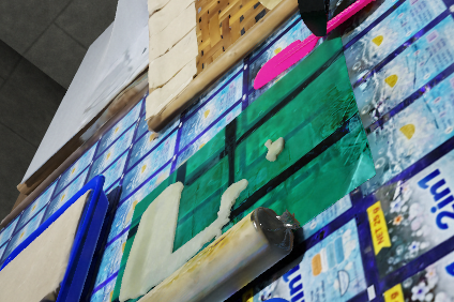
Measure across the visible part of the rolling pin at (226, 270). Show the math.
Actual span ≈ 4.2 cm
Edge pixels: (207, 246), (240, 288)
Span in the image = √((240 − 207)² + (288 − 246)²) = 53 px
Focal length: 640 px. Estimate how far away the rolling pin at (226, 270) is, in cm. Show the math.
Distance = focal length × actual span / span in the image = 640 × 4.2 / 53 = 50.7 cm
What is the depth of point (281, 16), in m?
0.83
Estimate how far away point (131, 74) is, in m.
1.17
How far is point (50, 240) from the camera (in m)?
0.87
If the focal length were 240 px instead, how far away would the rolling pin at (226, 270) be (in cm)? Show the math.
Distance = focal length × actual span / span in the image = 240 × 4.2 / 53 = 19.0 cm
